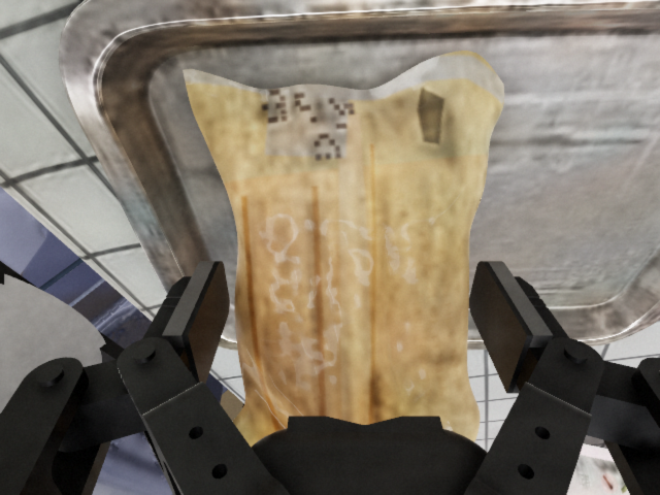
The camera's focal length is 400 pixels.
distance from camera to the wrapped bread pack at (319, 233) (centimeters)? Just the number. 11.7
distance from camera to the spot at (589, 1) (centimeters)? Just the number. 10.3
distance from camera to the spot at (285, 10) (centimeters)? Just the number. 10.4
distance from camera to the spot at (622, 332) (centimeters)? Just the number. 21.8
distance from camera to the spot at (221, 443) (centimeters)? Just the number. 6.9
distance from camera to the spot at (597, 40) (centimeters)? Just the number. 12.2
